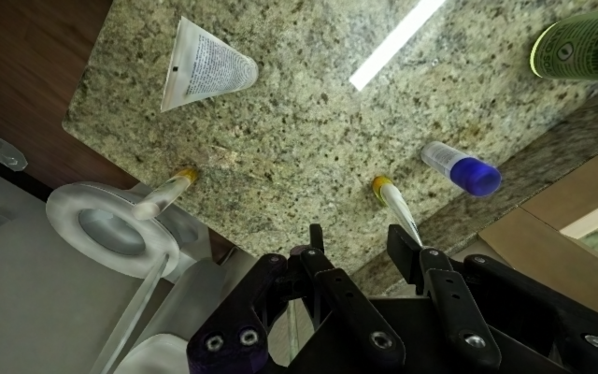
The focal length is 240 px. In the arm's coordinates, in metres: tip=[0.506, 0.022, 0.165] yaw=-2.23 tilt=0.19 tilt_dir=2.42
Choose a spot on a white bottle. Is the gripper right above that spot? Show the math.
White bottle: at (148, 204)
Going straight down, the gripper lands at: (328, 147)
Error right in the picture ≈ -0.223 m
Error up in the picture ≈ -0.037 m
Picture right, in the arm's axes = (cos(yaw), sin(yaw)) = (cos(-2.23), sin(-2.23)) = (-0.612, -0.790)
Picture up, in the arm's axes = (-sin(yaw), cos(yaw)) = (0.790, -0.612)
Move = error right * picture right + error up * picture up = -0.223 * (-0.612, -0.790) + (-0.037) * (0.790, -0.612) = (0.107, 0.199) m
Goal = tip + move = (0.506, 0.022) + (0.107, 0.199) = (0.613, 0.221) m
Distance to move = sqrt(0.107^2 + 0.199^2) = 0.226 m
Lined up (within 0.02 m)? 0.226 >= 0.02, so no
